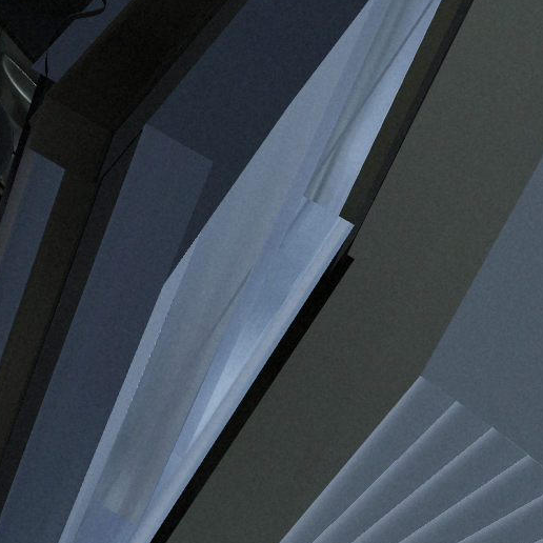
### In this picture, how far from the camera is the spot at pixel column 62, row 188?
232 centimeters.

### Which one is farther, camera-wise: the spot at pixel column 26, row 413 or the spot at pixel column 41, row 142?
The spot at pixel column 26, row 413.

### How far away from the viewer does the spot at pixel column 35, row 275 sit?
241 centimeters.

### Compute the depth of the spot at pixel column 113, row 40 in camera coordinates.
230 centimeters.

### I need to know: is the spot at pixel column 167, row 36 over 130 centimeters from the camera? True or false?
True.

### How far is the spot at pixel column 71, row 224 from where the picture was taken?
234 centimeters.

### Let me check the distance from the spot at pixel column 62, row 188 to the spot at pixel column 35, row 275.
14 centimeters.

